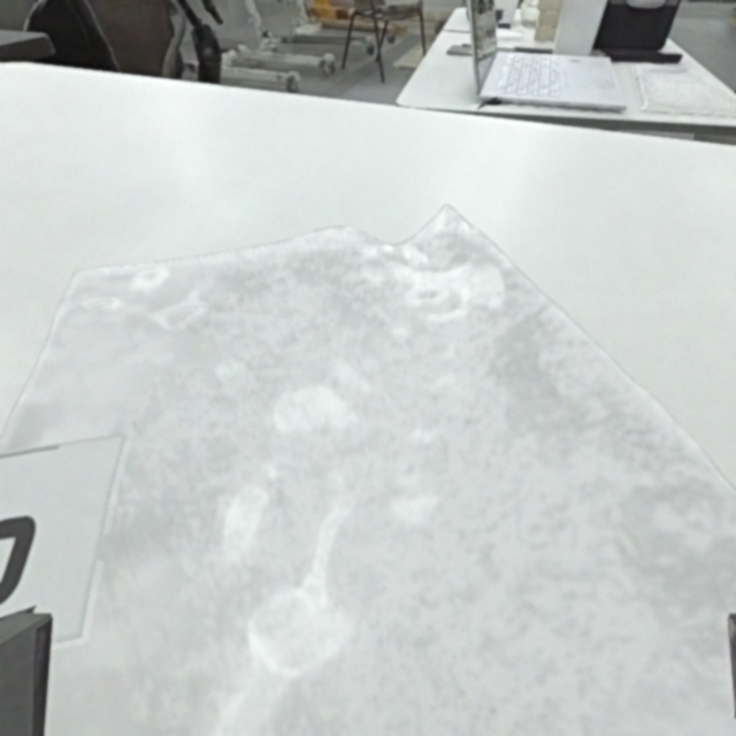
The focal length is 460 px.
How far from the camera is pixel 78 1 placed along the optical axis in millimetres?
1363

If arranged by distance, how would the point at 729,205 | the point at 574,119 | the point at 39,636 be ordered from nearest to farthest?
the point at 39,636, the point at 729,205, the point at 574,119

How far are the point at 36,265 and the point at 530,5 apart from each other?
158.6cm

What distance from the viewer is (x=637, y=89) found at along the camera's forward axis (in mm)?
854

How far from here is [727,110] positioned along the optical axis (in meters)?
0.749

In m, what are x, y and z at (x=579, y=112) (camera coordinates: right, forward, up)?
(0.349, 0.767, 0.424)

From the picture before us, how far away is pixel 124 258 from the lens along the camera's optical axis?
23.3 cm

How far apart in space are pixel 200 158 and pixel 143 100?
174 millimetres

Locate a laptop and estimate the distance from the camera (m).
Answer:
(575, 81), 0.857 m

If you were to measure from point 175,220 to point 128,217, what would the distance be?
0.092ft

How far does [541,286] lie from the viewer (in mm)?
216

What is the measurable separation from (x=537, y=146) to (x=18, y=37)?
4.053ft

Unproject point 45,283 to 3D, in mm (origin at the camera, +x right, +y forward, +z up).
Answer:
(-151, 217, 40)

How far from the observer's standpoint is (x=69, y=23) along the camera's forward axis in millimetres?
1356

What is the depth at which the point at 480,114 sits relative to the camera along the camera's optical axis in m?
0.778

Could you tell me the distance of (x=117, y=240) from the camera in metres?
0.246

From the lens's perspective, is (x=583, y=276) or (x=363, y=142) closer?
(x=583, y=276)
